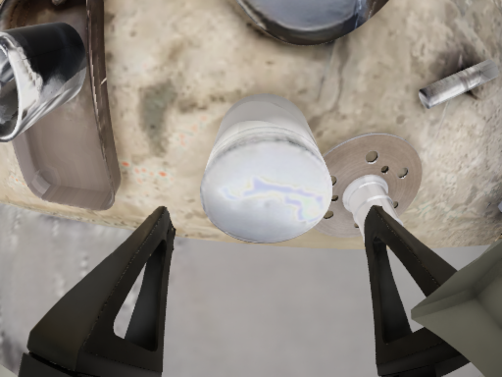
pointing line of jaws within 50 mm of the steel shaft No.
The spot at pixel 317,34, left or right of the fingertips, and how much? Use a full sentence. The left/right displacement of the spot at pixel 317,34 relative to the tool tip is 24 mm to the right.
I want to know how far the steel shaft is from the camera. Use a full sentence. The estimated depth of the steel shaft from the camera is 110 mm.
